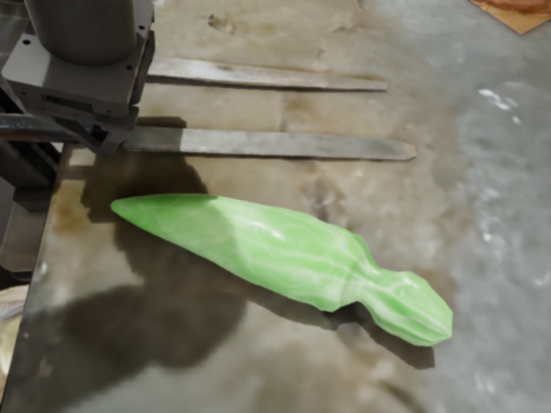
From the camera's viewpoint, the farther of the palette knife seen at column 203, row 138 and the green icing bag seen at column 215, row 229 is the palette knife.
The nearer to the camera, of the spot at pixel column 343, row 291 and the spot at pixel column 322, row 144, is the spot at pixel column 343, row 291.
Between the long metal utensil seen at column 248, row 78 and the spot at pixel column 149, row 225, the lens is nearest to the spot at pixel column 149, row 225.
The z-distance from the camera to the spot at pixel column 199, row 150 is 0.293 m.
